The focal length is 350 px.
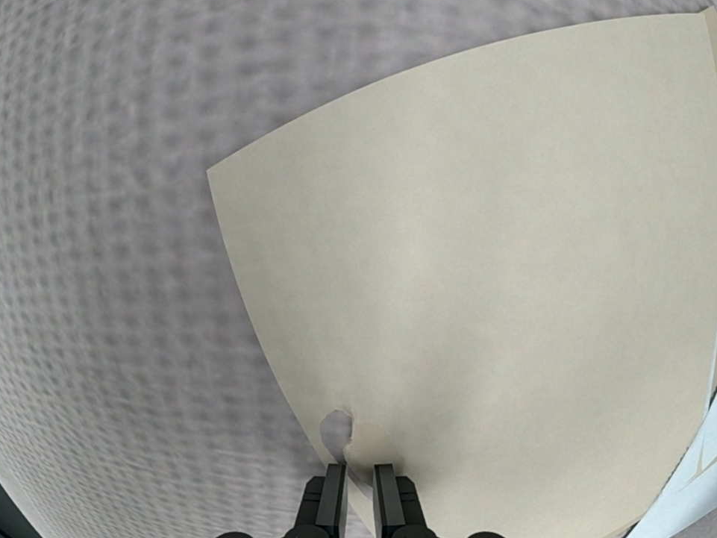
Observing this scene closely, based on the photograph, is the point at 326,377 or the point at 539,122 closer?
the point at 539,122

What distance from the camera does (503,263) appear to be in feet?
0.306

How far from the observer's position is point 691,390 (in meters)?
0.108

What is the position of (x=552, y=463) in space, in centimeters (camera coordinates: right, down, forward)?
(8.3, 8.2, 11.6)

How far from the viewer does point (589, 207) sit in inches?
3.45

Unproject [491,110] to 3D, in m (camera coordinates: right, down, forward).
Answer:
(0.035, -0.042, 0.082)

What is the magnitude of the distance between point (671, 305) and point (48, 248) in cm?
23.9

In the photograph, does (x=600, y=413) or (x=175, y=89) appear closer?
(x=175, y=89)

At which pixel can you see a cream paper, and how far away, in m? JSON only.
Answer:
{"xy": [458, 333], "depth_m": 0.099}

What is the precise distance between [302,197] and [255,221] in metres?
0.015

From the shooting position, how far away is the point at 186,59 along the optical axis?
8.0cm

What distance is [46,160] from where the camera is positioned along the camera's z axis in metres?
0.086

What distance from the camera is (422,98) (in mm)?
81

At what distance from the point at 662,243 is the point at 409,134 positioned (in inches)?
3.81

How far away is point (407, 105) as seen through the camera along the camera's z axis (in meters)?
0.082

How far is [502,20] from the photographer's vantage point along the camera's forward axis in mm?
75

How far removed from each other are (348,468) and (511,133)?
4.98 inches
